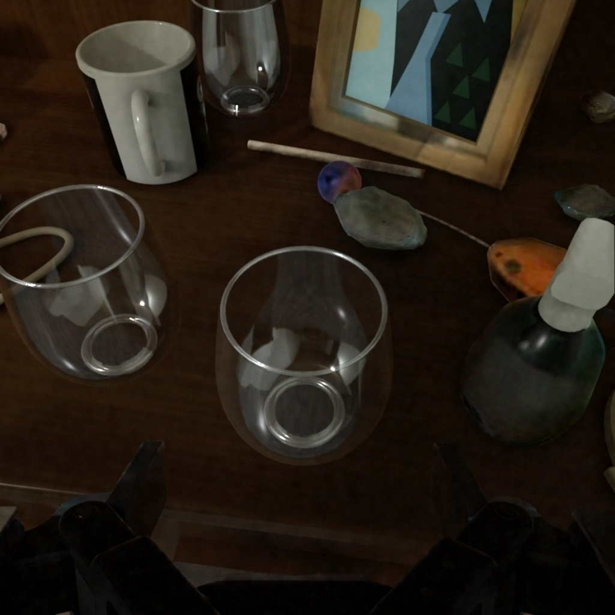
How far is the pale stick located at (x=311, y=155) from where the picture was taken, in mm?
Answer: 438 mm.
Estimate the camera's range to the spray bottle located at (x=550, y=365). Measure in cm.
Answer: 24.4 cm.
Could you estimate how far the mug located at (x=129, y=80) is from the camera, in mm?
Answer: 352 mm.
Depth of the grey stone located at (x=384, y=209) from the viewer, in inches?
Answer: 13.3 in.
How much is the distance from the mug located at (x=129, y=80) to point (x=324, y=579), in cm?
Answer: 33.5 cm.
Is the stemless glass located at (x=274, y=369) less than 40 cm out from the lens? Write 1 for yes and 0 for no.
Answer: 1
